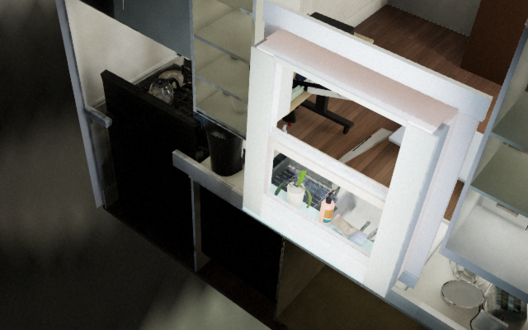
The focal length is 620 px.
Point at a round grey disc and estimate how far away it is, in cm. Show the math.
Pixel: (472, 295)
Opposite edges: (443, 285), (479, 305)
Apparent size = sqrt((479 - 443)^2 + (305 - 285)^2) = 41 px
Real size ≈ 19.0 cm
Distance from the camera = focal length * real size / apparent size = 620 * 19.0 / 41 = 287.3 cm
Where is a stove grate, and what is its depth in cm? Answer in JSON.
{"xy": [172, 67], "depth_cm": 419.9}
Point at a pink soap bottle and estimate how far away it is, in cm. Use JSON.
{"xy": [329, 206], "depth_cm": 286.7}
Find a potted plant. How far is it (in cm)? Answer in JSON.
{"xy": [295, 192], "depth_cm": 295.7}
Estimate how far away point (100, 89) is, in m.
3.90
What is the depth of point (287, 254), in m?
3.42
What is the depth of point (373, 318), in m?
3.83
